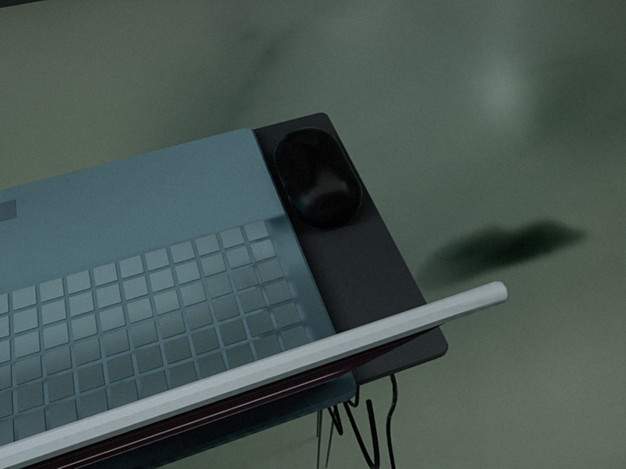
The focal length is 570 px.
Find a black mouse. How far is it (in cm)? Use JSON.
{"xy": [297, 160], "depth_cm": 44.0}
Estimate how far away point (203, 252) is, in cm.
41.6
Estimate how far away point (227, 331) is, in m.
0.38
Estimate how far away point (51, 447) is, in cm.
11.8
